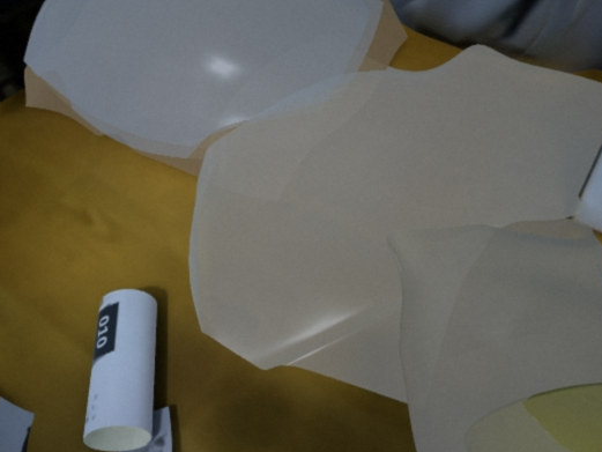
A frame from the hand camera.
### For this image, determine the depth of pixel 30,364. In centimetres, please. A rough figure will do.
32

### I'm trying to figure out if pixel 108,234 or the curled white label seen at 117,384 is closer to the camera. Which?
curled white label seen at 117,384

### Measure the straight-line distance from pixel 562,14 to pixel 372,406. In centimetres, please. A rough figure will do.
28

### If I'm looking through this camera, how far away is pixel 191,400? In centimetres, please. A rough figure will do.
30

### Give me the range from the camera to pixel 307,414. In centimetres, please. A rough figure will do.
29

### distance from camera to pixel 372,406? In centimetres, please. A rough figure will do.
28

